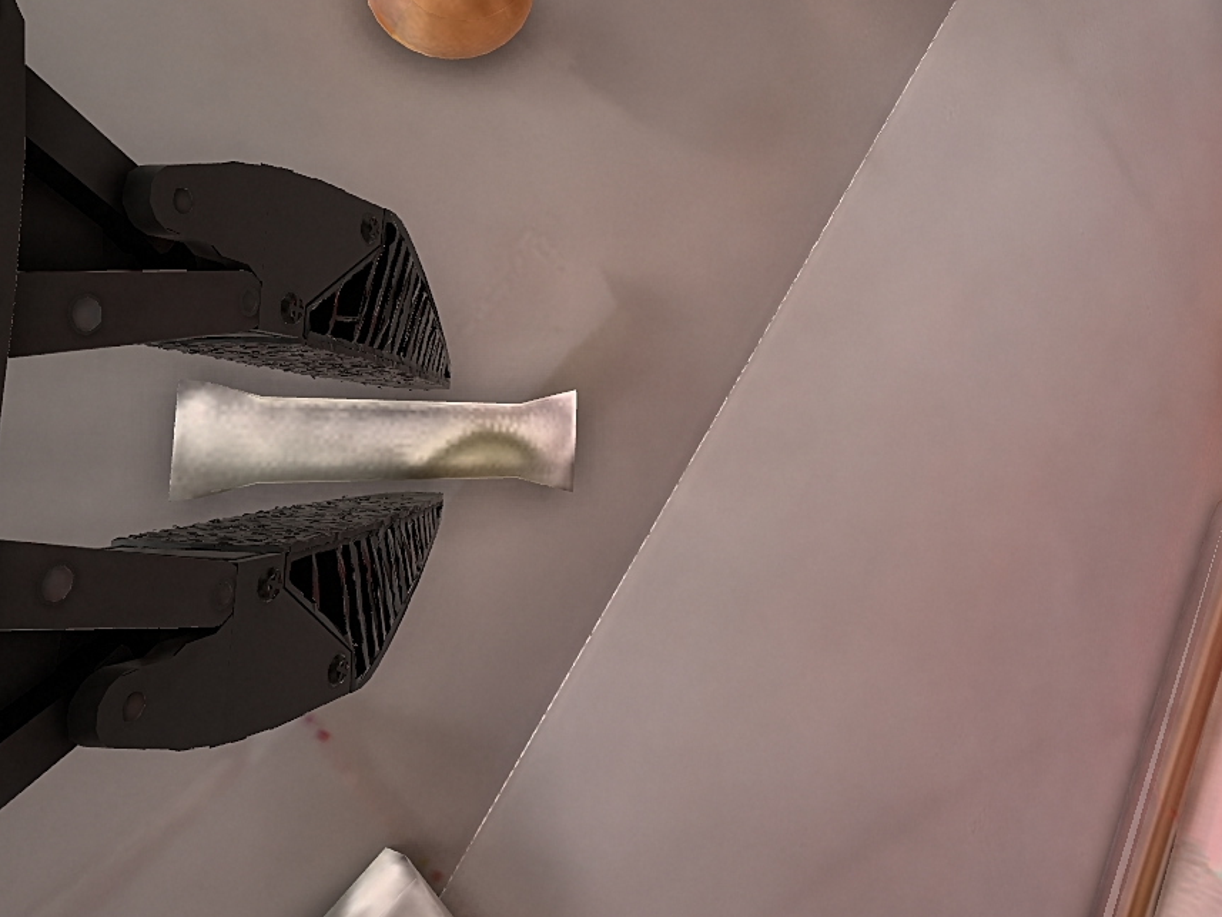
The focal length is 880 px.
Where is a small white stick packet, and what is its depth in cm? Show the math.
Location: (213, 424)
Edges: (174, 440), (576, 440)
Apparent span = 576 - 174 = 402 px
Actual span ≈ 8.1 cm
Depth = focal length · actual span / apparent span = 880 · 8.1 / 402 = 17.7 cm
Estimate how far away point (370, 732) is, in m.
0.204
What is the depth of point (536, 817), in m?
0.225
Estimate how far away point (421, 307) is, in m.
0.169
